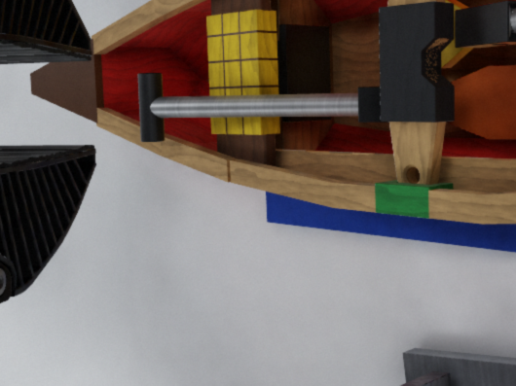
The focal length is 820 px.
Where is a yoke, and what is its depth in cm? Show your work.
Pixel: (423, 35)
Edge pixels: (379, 75), (442, 75)
Apparent size = 442 - 379 = 63 px
True size ≈ 2.0 cm
Depth = focal length * true size / apparent size = 820 * 2.0 / 63 = 26.0 cm
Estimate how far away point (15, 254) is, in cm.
15.6
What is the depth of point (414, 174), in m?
0.26
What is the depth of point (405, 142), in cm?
25.8
